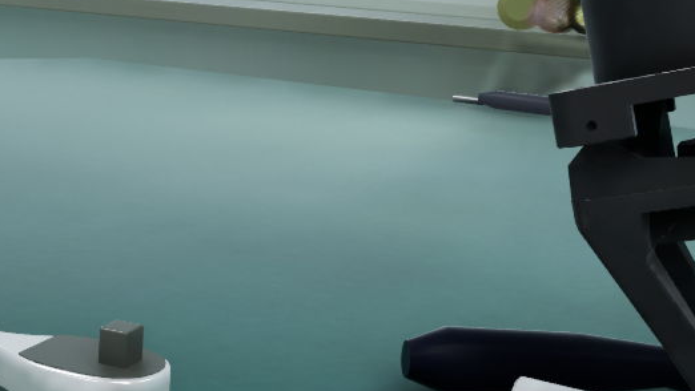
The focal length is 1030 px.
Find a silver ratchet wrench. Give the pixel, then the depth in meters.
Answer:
[60, 381], 0.286 meters

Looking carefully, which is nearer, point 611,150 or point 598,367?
point 611,150

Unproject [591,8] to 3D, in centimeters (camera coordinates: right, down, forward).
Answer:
(6.4, -4.9, 26.9)

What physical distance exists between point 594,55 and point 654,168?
0.136 feet

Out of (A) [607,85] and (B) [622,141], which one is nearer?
(A) [607,85]

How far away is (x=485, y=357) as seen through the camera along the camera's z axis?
0.33 meters

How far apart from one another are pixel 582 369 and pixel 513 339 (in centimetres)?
2.4

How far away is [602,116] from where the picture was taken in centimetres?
23.7

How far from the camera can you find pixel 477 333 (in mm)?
330

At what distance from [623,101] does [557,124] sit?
1.7 cm

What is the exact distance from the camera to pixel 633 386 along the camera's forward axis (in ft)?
1.11

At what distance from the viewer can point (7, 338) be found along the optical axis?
0.31 meters

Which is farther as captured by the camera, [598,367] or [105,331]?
[598,367]

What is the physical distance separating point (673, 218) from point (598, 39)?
5.1 centimetres

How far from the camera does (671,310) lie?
26.0 cm

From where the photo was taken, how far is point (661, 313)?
261mm

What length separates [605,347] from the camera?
0.34 metres

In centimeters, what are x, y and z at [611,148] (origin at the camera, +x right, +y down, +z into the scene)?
(6.7, -1.2, 25.9)
